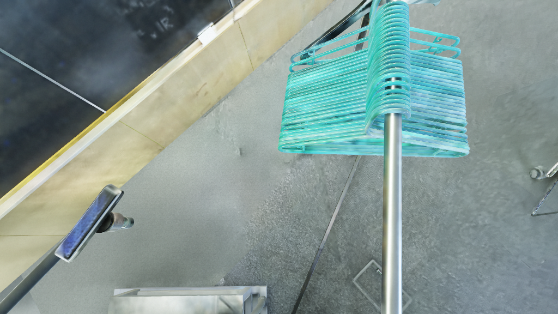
### What distance is there between the green hanger at 348,86 and the spot at pixel 377,67? I need it in inches. Round it. Format: JSON
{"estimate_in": 5}

### Compute the depth of the green hanger at 348,86 in camera coordinates. I need it in inches. Round it. Format: JSON
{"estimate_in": 22}

### How much distance separates the camera from the spot at pixel 377,67? I need it in inches. Round it. Format: JSON
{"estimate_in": 17}

### Tell me which of the clothes rack at 392,285 and the spot at pixel 237,248 is more distant from the lens. Format: JSON
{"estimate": "spot at pixel 237,248"}

### Find the distance between the spot at pixel 315,238 and the clothes rack at 392,285. I need it in inches. Round it. Format: JSON
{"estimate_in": 63}

### For this image, determine the depth of the spot at pixel 315,238. I need it in inches. Round it. Format: JSON
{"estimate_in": 74}

### Not the pixel distance, the real one: how far is the spot at pixel 148,237 from the spot at pixel 292,200? I need it in inches. Round it. Format: JSON
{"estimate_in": 46}

### I'd like to know the distance between the spot at pixel 97,207 and the spot at pixel 388,91. I need it in inches. Round it. Format: JSON
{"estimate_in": 24}

